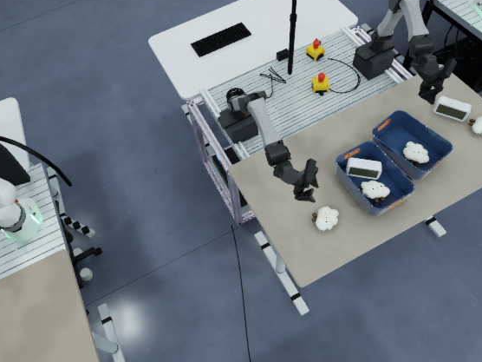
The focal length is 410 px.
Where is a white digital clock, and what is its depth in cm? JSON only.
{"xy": [375, 171], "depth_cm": 167.1}
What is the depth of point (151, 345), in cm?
231.5
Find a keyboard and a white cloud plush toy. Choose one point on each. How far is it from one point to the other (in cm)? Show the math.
Keyboard: pixel (226, 38), depth ≈ 248.8 cm
White cloud plush toy: pixel (328, 220), depth ≈ 160.4 cm
Difference across the image ≈ 103.8 cm
Depth difference = 248.8 − 160.4 = 88.4 cm
Total distance = √(difference across the image² + depth difference²) = √(103.8² + 88.4²) = 136.3 cm
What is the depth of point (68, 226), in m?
2.745
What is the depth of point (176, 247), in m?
2.611
